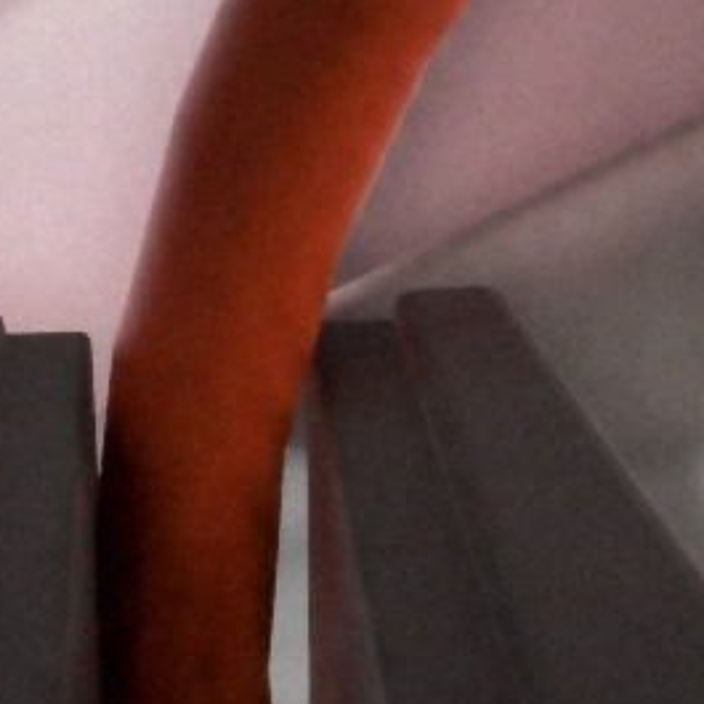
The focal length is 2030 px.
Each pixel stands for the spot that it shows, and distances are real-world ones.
what is distance between the spot at (673, 227) and the spot at (240, 569)
about 36 millimeters
what is distance between the spot at (537, 11) and the spot at (665, 484)
about 24 millimeters
what is distance between the spot at (184, 195) and the spot at (46, 290)
about 34 millimeters
Where along the depth axis is the spot at (537, 11), counting from the camera?
about 91 millimeters
What's the z-distance of the spot at (184, 195) from the camera?
about 62 millimeters
How far away does the spot at (665, 484) sit from the point where this was shot?
about 99 millimeters
